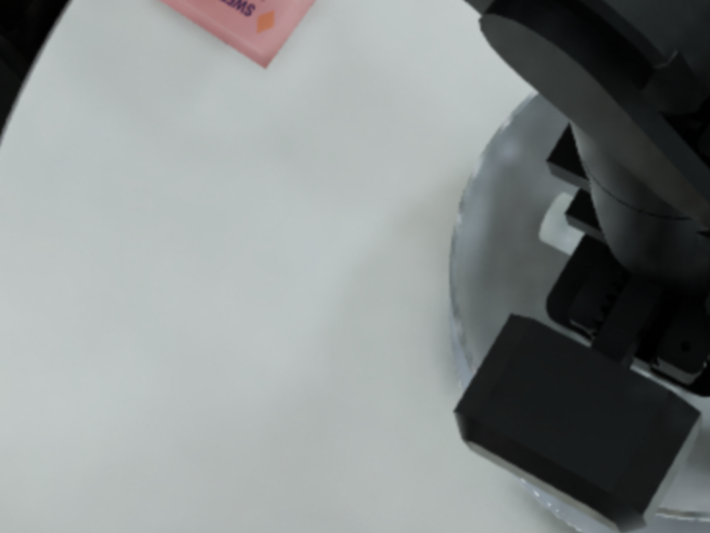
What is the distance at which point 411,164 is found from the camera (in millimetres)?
673

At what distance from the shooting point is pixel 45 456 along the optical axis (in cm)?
66.7

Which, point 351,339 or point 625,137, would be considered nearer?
point 625,137

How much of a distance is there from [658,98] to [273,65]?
1.164 feet

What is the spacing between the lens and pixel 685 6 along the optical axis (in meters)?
0.324

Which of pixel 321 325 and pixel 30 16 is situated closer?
pixel 321 325

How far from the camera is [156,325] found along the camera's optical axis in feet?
2.209

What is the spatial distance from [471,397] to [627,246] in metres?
0.063

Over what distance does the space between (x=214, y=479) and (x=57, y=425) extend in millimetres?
68

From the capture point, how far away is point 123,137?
2.292 ft

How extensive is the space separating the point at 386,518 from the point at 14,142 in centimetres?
22.1

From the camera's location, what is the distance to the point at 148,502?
65.4cm

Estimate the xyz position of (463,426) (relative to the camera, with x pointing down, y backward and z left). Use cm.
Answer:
(4.6, -49.3, -3.1)

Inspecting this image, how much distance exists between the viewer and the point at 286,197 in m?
0.678

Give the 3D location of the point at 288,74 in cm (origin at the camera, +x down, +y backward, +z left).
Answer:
(-7.7, -69.3, 2.7)

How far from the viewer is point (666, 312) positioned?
19.72 inches

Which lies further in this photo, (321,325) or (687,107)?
(321,325)

